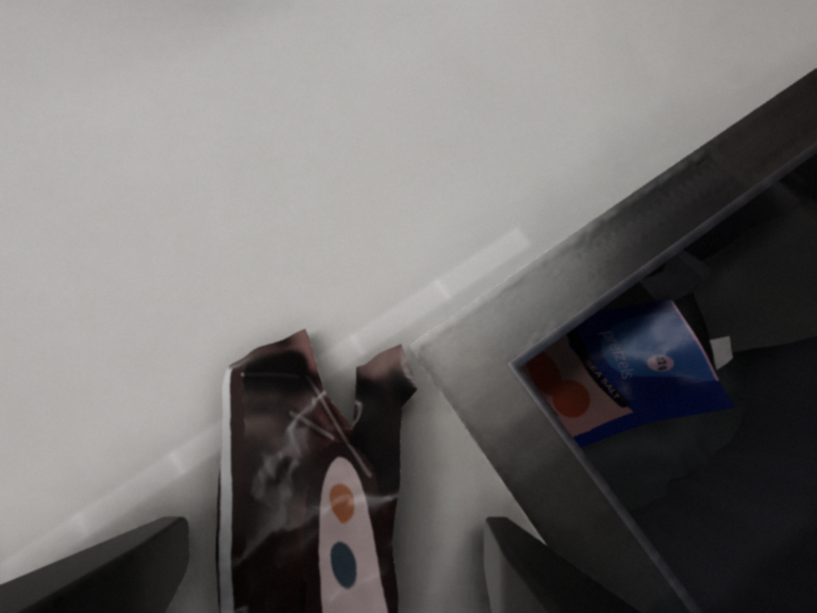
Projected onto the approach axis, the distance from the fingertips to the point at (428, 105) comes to 0.034 m.
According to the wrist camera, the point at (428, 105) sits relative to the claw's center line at 0.097 m up.
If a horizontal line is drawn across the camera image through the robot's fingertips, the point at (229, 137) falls above it.
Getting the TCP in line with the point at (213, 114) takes 0.038 m left and 0.095 m up.
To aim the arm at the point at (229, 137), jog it 0.033 m left and 0.088 m up.
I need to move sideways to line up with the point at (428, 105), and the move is 0.019 m right.
